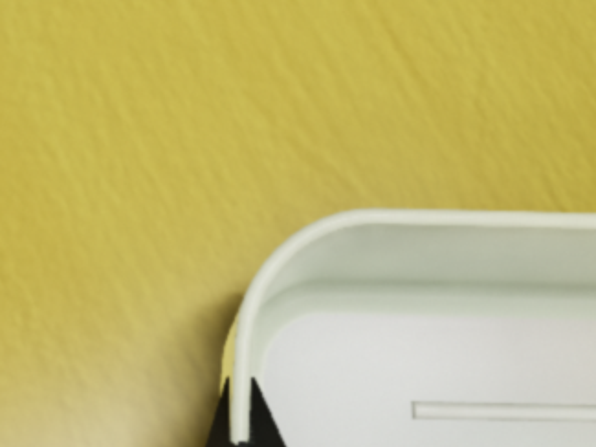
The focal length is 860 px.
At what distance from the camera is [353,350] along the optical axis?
0.165 meters

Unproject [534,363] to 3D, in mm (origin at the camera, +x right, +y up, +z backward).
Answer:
(44, -26, -171)

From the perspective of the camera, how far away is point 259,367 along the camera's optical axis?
0.529 ft

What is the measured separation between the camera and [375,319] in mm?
168

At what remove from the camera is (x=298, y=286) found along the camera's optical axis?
0.163m

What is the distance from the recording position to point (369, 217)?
4.98 inches

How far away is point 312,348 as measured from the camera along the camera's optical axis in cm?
16.4

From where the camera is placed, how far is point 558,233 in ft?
0.444

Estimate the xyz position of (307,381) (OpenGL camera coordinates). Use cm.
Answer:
(0.1, -2.9, -16.2)

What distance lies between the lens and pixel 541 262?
15.4 cm

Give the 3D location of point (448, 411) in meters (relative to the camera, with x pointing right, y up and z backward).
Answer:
(0.027, -0.034, -0.164)

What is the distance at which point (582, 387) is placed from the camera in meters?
0.171
